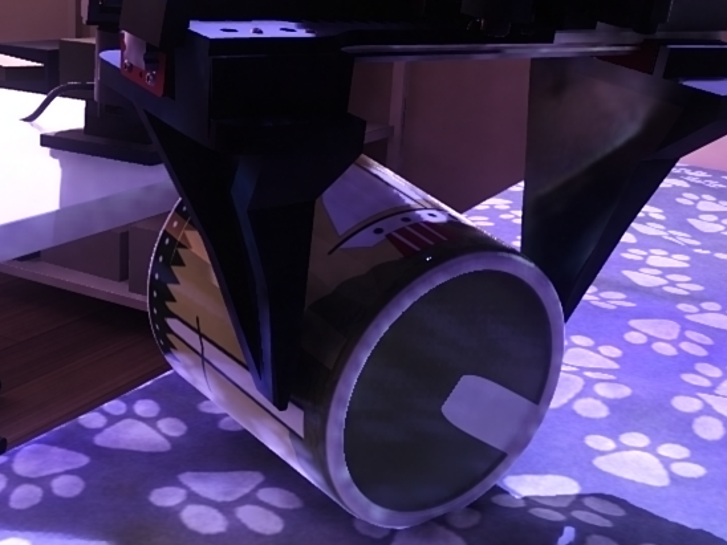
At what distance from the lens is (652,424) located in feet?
1.105

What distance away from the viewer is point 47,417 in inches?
76.00

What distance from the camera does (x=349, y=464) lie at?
23.8 centimetres

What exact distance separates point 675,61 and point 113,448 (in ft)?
0.622

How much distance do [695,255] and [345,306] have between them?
14.24 inches

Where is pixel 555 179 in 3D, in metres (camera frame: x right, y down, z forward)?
(0.052, -0.026, 0.276)

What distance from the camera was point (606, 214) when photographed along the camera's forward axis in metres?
0.263

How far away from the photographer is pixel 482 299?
243mm

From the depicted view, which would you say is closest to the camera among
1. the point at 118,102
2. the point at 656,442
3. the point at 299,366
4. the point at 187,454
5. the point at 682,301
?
the point at 299,366

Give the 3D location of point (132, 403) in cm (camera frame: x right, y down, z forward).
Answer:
(-7.6, 4.3, 32.5)

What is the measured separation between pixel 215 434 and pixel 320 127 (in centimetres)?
16.3

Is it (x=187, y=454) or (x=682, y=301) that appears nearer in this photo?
(x=187, y=454)

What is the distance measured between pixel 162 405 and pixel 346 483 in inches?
4.32

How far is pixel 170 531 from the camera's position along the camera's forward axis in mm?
255

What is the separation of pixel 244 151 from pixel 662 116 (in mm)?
128

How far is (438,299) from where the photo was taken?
0.234m

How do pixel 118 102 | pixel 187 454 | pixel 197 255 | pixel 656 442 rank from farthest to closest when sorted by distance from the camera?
pixel 118 102
pixel 656 442
pixel 187 454
pixel 197 255

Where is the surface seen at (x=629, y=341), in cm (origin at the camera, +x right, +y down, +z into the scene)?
(10.7, 2.8, 41.3)

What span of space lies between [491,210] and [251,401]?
385 millimetres

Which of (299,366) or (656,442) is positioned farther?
(656,442)

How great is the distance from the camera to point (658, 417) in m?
0.340

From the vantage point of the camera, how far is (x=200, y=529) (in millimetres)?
256
